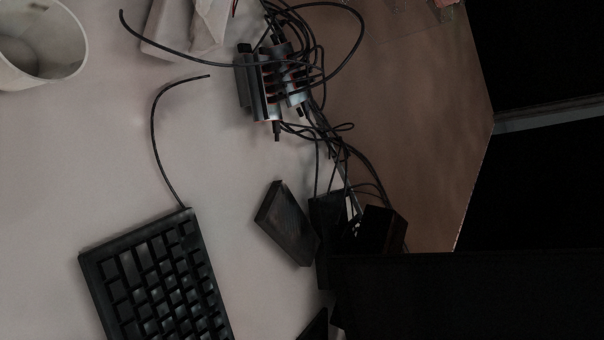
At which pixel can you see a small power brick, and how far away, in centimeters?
[280,221], 63.4 centimeters

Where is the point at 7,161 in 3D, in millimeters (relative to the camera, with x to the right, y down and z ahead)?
(-269, -8, 382)

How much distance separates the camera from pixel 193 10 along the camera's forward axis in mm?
515

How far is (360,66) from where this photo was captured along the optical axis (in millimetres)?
915

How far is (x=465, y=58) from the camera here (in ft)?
5.182

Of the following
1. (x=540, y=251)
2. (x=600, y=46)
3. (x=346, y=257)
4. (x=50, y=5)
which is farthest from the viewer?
(x=600, y=46)

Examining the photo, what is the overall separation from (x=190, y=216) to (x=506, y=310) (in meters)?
0.359

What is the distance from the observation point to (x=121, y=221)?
0.461 m

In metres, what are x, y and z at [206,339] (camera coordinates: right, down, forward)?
(-0.115, 0.203, 0.504)

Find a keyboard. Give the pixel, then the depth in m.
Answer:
(161, 271), 0.468 m

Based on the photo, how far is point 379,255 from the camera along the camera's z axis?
1.582 feet

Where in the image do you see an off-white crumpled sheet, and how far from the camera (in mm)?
(204, 37), 484 mm

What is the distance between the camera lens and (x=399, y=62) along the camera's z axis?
42.81 inches

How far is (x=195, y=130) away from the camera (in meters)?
0.554

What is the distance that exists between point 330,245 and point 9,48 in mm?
525

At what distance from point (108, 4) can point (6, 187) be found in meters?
0.231

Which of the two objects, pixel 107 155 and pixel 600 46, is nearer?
pixel 107 155

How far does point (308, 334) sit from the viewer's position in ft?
2.232

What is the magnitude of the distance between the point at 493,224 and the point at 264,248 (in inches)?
38.83

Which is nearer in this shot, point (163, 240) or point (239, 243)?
point (163, 240)
